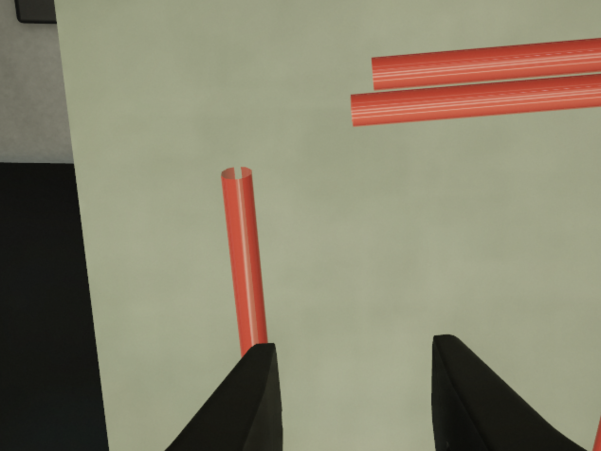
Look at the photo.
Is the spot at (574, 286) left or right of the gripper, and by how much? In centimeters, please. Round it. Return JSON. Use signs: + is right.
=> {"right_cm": 4}
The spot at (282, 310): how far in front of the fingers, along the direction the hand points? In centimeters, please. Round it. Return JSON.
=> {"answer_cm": 4}
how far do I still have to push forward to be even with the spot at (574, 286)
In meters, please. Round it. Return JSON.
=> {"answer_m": 0.05}
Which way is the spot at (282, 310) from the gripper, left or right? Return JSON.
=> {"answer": "left"}
